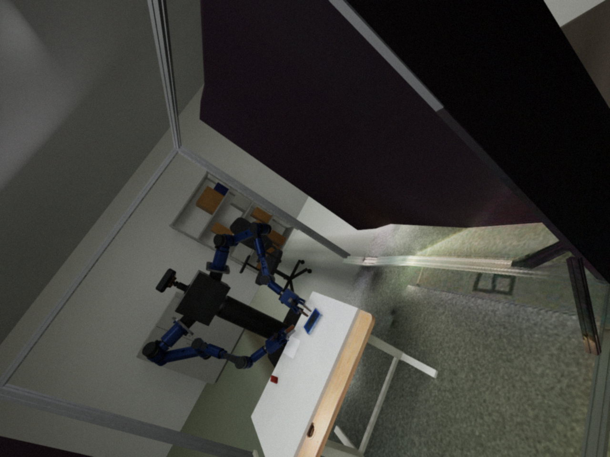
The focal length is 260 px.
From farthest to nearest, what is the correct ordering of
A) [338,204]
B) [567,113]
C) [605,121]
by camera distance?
[338,204] > [605,121] > [567,113]

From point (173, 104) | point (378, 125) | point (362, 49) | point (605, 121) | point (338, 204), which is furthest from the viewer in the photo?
point (338, 204)

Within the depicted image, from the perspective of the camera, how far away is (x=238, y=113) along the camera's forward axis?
6.233ft

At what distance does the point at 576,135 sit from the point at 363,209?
67.62 inches

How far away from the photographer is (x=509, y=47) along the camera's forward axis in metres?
0.524

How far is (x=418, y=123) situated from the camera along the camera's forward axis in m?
1.120

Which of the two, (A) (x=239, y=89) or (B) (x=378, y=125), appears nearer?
(B) (x=378, y=125)

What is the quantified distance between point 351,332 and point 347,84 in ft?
3.685

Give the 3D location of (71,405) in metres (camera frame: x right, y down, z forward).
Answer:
(-1.589, 1.209, 1.751)

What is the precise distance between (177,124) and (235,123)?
1.442 ft

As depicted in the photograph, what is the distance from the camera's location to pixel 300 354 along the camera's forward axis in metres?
1.424

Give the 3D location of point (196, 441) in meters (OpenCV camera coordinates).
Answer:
(-0.854, 1.680, 2.026)

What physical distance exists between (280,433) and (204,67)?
2.059 m

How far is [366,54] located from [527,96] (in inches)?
23.93

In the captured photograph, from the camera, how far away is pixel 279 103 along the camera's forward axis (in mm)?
1503

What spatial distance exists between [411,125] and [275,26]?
698 mm

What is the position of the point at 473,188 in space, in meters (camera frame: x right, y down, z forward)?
(0.863, -0.206, 1.318)

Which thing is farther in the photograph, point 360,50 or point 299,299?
point 299,299

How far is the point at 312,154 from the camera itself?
1.897 m

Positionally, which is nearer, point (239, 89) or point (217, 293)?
point (239, 89)

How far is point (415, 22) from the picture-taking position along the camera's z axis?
0.417 meters

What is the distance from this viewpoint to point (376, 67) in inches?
38.86

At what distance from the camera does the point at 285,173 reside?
2379mm
